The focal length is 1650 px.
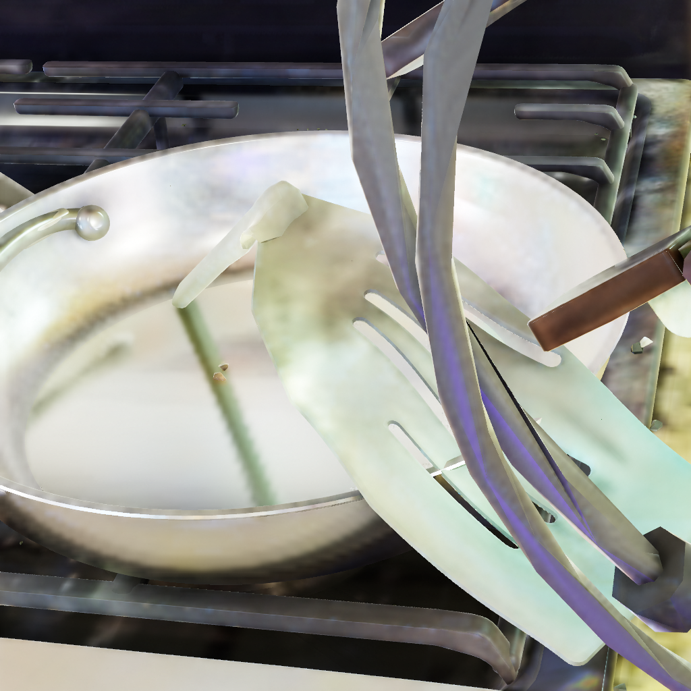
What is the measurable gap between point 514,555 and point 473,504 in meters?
0.022

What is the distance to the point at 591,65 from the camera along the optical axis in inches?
34.39

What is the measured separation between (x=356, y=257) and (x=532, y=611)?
144 millimetres

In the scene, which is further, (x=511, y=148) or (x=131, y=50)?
(x=131, y=50)

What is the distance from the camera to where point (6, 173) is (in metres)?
0.932

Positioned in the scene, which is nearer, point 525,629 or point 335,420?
point 525,629

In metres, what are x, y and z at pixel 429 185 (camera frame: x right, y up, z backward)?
(0.007, 0.014, -0.145)

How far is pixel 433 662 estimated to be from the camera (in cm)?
56.5

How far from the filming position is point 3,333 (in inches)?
25.75

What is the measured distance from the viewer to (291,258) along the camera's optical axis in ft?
1.791

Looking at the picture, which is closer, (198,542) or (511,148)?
(198,542)

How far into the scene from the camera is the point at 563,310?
13.35 inches

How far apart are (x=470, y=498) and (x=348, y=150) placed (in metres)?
0.253

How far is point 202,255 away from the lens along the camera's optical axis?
0.708m

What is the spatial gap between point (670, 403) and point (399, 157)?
15.4cm

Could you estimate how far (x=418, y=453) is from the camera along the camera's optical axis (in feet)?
1.916

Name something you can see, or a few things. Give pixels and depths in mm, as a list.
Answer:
- stove grate (492, 645): 511 mm
- slotted spatula (318, 295): 536 mm

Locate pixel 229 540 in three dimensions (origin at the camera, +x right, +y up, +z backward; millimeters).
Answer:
(-35, -58, -494)
